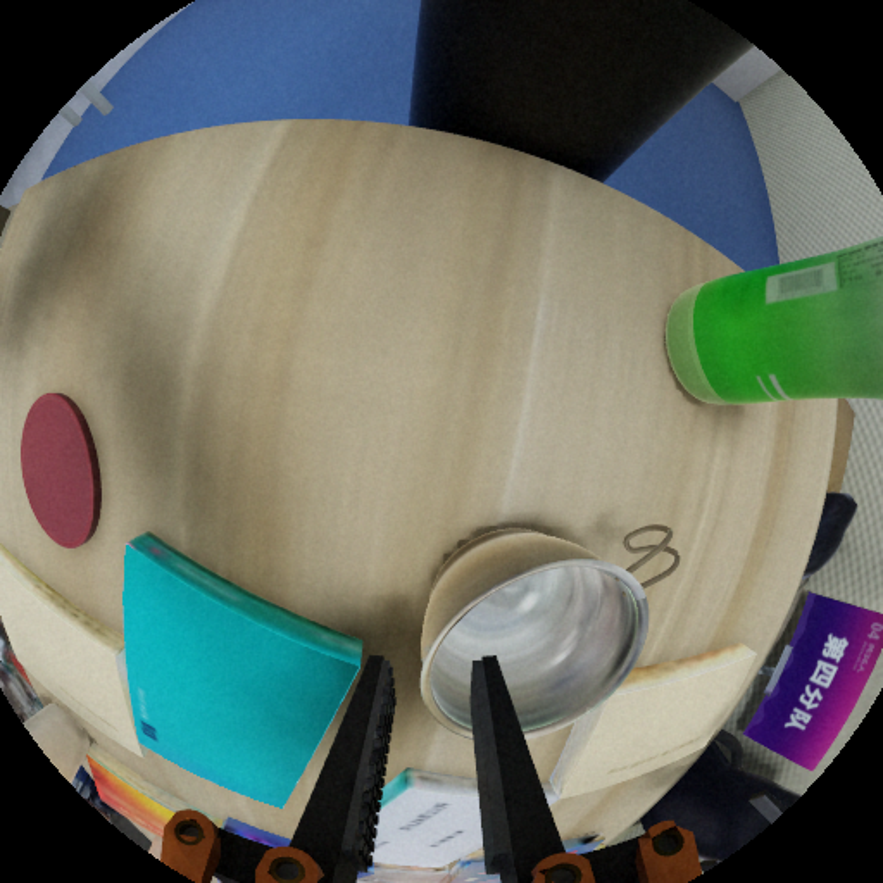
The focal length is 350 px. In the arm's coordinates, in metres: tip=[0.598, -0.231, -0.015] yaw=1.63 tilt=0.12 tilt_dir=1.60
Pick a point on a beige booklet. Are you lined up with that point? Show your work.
Beige booklet: pixel (642, 738)
Going straight down, the gripper lands at: (425, 635)
Offset right in the picture ≈ 0.156 m
Offset up in the picture ≈ -0.147 m
Picture right, in the arm's axes = (cos(yaw), sin(yaw)) = (cos(1.63), sin(1.63)) = (-0.059, 0.998)
Picture up, in the arm's axes = (-sin(yaw), cos(yaw)) = (-0.998, -0.059)
Move = offset right · picture right + offset up · picture up = 0.156 · (-0.059, 0.998) + (-0.147) · (-0.998, -0.059) = (0.138, 0.164) m
Target = tip + move = (0.598, -0.231) + (0.138, 0.164) = (0.736, -0.067) m
Length of the move = √(0.138² + 0.164²) = 0.214 m
Lined up (within 0.02 m)? 0.214 ≥ 0.02, so no
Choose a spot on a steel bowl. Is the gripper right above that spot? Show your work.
Steel bowl: pixel (563, 623)
Going straight down, the gripper lands at: (425, 635)
Offset right in the picture ≈ 0.066 m
Offset up in the picture ≈ -0.016 m, after correcting for the viewing angle (in raw pixels, the point is above the landing spot)
Picture right, in the arm's axes = (cos(yaw), sin(yaw)) = (cos(1.63), sin(1.63)) = (-0.059, 0.998)
Picture up, in the arm's axes = (-sin(yaw), cos(yaw)) = (-0.998, -0.059)
Move = offset right · picture right + offset up · picture up = 0.066 · (-0.059, 0.998) + (-0.016) · (-0.998, -0.059) = (0.012, 0.067) m
Target = tip + move = (0.598, -0.231) + (0.012, 0.067) = (0.610, -0.164) m
Length of the move = √(0.012² + 0.067²) = 0.068 m
Lined up (within 0.02 m)? 0.068 ≥ 0.02, so no
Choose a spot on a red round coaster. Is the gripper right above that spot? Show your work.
Red round coaster: pixel (59, 463)
Going straight down, the gripper lands at: (425, 635)
Offset right in the picture ≈ -0.208 m
Offset up in the picture ≈ 0.061 m
Picture right, in the arm's axes = (cos(yaw), sin(yaw)) = (cos(1.63), sin(1.63)) = (-0.059, 0.998)
Picture up, in the arm's axes = (-sin(yaw), cos(yaw)) = (-0.998, -0.059)
Move = offset right · picture right + offset up · picture up = -0.208 · (-0.059, 0.998) + 0.061 · (-0.998, -0.059) = (-0.049, -0.211) m
Target = tip + move = (0.598, -0.231) + (-0.049, -0.211) = (0.549, -0.442) m
Length of the move = √((-0.049)² + (-0.211)²) = 0.217 m
Lined up (within 0.02 m)? 0.217 ≥ 0.02, so no
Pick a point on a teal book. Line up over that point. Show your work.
Teal book: pixel (231, 666)
Going straight down, the gripper lands at: (425, 635)
Offset right in the picture ≈ -0.092 m
Offset up in the picture ≈ -0.034 m
Picture right, in the arm's axes = (cos(yaw), sin(yaw)) = (cos(1.63), sin(1.63)) = (-0.059, 0.998)
Picture up, in the arm's axes = (-sin(yaw), cos(yaw)) = (-0.998, -0.059)
Move = offset right · picture right + offset up · picture up = -0.092 · (-0.059, 0.998) + (-0.034) · (-0.998, -0.059) = (0.039, -0.090) m
Target = tip + move = (0.598, -0.231) + (0.039, -0.090) = (0.637, -0.321) m
Length of the move = √(0.039² + (-0.090)²) = 0.098 m
Lined up already (within 0.02 m)? 0.098 ≥ 0.02, so no
